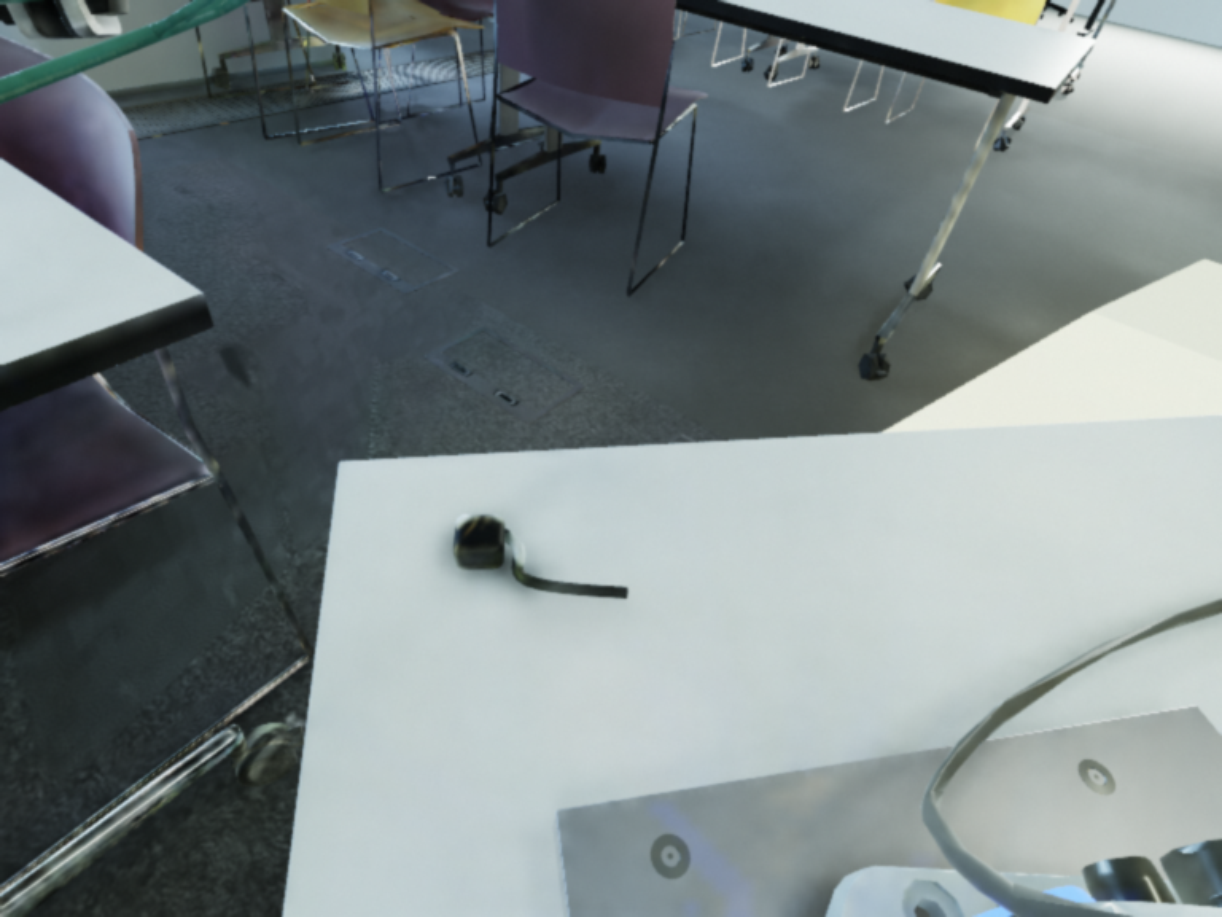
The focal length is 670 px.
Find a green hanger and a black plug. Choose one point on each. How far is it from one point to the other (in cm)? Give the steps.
Green hanger: pixel (147, 37), depth ~ 34.8 cm
Black plug: pixel (481, 543), depth ~ 27.3 cm
Gap across the image ~ 31.5 cm
Depth gap = 34.8 - 27.3 = 7.5 cm
Distance = sqrt(gap across the image**2 + depth gap**2) = sqrt(31.5**2 + 7.5**2) = 32.4 cm
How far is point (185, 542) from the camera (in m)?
1.160
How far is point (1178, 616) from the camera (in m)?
0.290
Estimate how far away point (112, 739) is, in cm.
91.8
